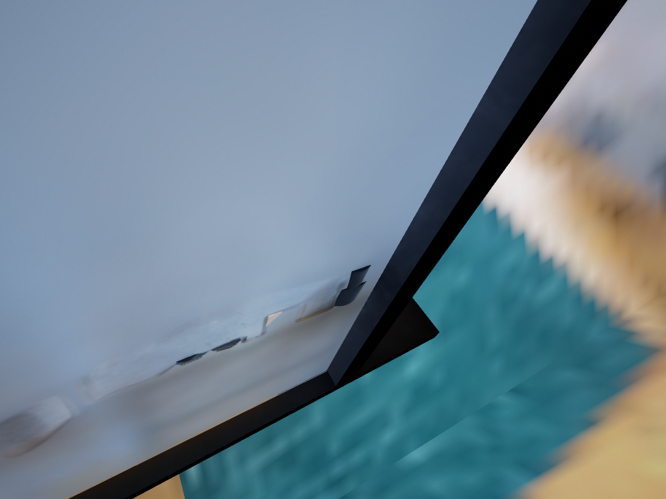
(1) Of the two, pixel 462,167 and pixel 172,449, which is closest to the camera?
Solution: Pixel 462,167
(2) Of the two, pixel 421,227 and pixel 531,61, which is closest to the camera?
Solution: Pixel 531,61
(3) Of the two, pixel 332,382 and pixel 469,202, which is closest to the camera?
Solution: Pixel 469,202
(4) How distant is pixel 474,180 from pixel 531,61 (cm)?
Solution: 31.4 centimetres
